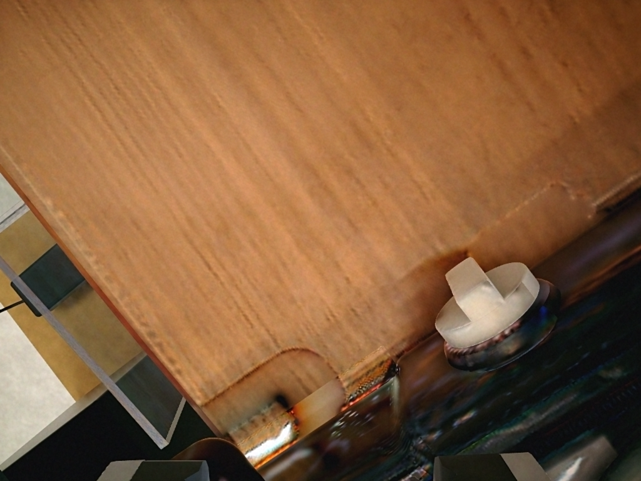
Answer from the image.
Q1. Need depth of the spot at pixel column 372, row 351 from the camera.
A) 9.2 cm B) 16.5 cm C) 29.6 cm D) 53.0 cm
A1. B

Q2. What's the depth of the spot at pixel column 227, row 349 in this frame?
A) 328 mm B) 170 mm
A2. B

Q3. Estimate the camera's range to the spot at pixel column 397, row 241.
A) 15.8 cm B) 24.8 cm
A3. A

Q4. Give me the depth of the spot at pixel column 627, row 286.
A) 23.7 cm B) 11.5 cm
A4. B

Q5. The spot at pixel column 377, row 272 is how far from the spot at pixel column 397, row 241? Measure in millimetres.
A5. 11 mm

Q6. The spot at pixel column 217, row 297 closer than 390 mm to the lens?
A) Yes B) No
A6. A

